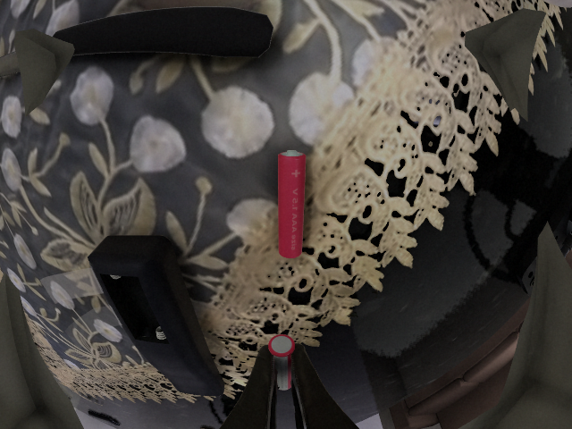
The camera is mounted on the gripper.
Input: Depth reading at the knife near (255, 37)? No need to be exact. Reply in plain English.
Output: Measured from the camera, the knife near (255, 37) is 7cm away.
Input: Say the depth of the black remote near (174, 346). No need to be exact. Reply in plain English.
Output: From the lens, the black remote near (174, 346) is about 11cm away.
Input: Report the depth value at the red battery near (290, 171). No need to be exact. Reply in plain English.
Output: From where the picture was taken, the red battery near (290, 171) is about 9cm away.
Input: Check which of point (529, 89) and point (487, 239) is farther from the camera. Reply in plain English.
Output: Looking at point (529, 89) and point (487, 239), the one further back is point (487, 239).
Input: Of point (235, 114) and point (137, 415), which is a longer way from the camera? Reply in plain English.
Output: Out of point (235, 114) and point (137, 415), the one further from the camera is point (137, 415).
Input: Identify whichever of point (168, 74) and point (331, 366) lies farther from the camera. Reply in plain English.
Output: When point (168, 74) and point (331, 366) are compared by camera distance, the farther is point (331, 366).
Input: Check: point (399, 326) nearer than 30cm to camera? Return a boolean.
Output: True
